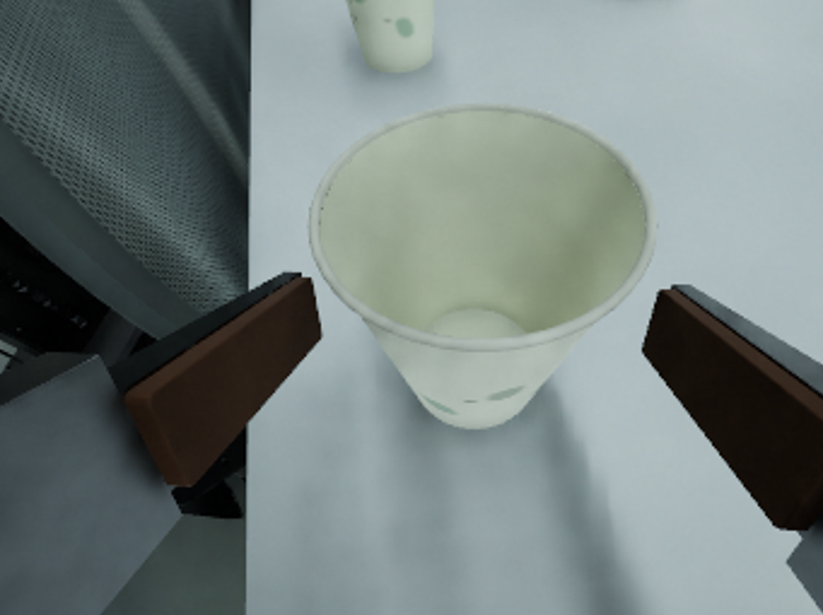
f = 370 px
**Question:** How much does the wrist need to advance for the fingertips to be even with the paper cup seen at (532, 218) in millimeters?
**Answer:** Along the tool axis, the paper cup seen at (532, 218) sits beyond the tool tip by 48 millimeters.

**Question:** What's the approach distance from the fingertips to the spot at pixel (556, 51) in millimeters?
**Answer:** The approach-axis offset between the TCP and the spot at pixel (556, 51) is 275 millimeters.

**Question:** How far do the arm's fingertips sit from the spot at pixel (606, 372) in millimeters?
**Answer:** Measured at the fingertips, my distance to the spot at pixel (606, 372) is 90 millimeters.

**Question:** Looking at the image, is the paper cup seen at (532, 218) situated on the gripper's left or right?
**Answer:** To bring the tool in line with the paper cup seen at (532, 218), nudge it right.

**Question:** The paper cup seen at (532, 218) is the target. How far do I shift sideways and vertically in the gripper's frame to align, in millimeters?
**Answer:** Aligning the claw with the paper cup seen at (532, 218) in the gripper's frame takes 15 millimeters to the right and 13 millimeters up.

